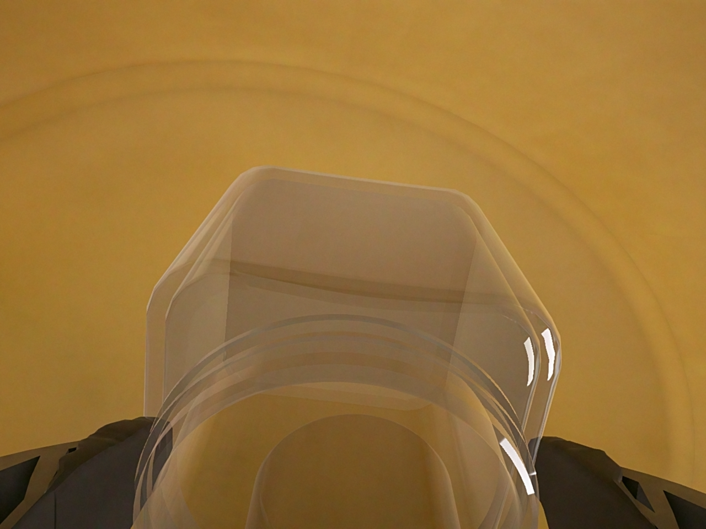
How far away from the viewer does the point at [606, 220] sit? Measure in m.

0.193 m

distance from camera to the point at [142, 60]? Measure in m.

0.175 m

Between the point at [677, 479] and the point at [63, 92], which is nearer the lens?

the point at [63, 92]

